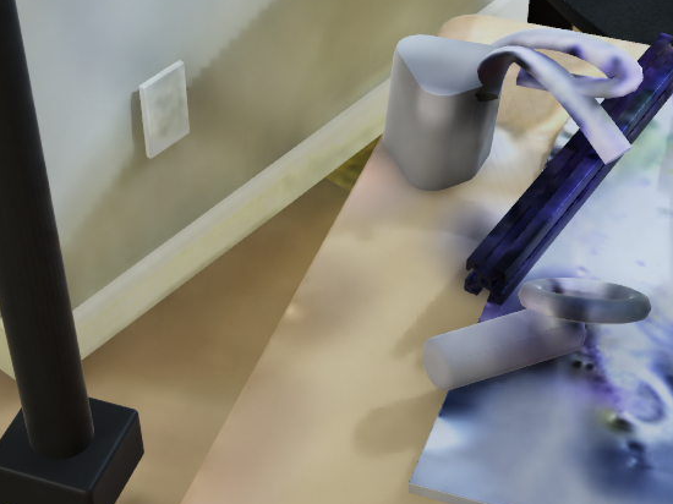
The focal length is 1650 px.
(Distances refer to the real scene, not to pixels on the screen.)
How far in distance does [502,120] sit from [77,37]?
0.95 metres

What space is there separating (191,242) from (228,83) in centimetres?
23.7

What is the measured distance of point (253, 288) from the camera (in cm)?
231.0

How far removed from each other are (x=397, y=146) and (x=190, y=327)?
124.1cm

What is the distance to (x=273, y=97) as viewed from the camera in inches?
90.21

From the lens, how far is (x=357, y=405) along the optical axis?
0.90 meters

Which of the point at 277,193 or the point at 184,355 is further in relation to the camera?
the point at 277,193

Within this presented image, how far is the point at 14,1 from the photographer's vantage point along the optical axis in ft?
2.18

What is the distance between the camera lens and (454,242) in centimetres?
99.9

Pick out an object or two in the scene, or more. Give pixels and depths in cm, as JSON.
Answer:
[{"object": "grey container", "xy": [427, 122], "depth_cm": 100.6}]

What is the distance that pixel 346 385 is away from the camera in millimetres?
914

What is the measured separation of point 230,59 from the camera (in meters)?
2.17

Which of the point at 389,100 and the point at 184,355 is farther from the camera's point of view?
the point at 184,355

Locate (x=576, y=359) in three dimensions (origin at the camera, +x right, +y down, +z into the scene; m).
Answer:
(0.134, 0.059, 0.914)

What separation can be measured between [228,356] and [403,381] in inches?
51.68

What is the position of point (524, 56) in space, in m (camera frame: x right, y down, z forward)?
(0.114, -0.119, 1.004)

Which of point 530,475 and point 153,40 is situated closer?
point 530,475

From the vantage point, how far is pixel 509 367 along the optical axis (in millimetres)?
887
